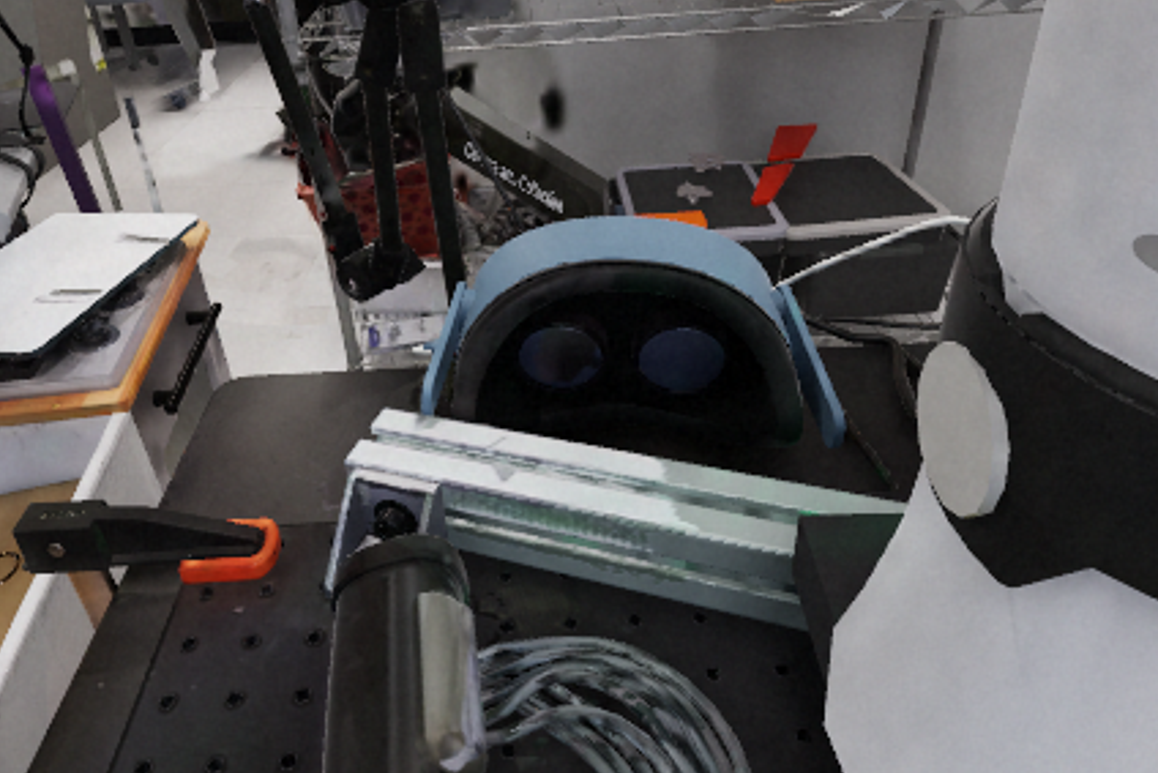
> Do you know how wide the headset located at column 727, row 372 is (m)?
0.109 meters.
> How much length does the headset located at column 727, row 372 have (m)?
0.175 meters.
